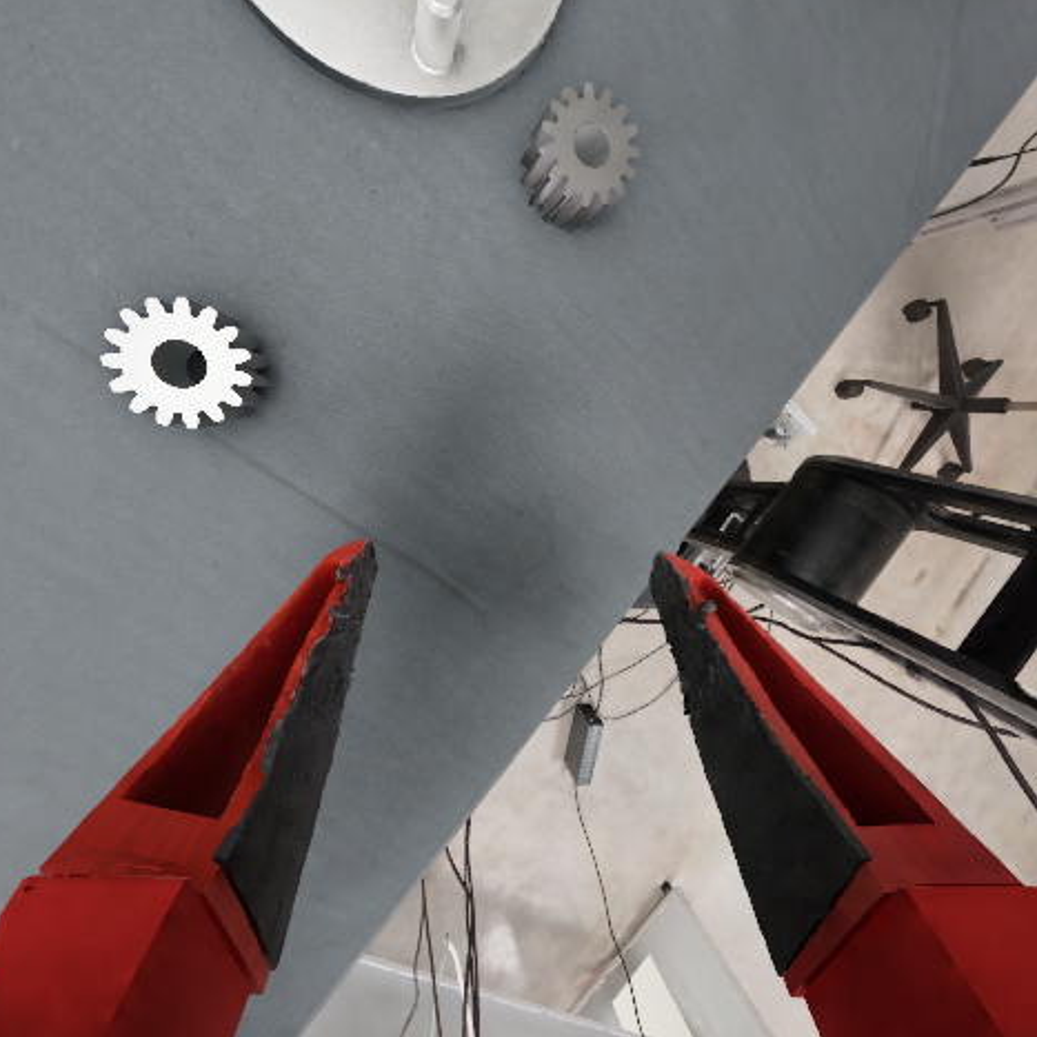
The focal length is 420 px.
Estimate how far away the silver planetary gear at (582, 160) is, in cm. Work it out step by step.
Physical size ≈ 4.3 cm
Endpoints: (539, 117), (619, 197)
Apparent size = √((619 − 539)² + (197 − 117)²) = 113 px
Distance = focal length × physical size ÷ apparent size = 420 × 4.3 ÷ 113 = 16.0 cm
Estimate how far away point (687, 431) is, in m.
0.226
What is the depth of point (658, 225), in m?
0.202
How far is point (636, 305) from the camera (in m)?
0.206
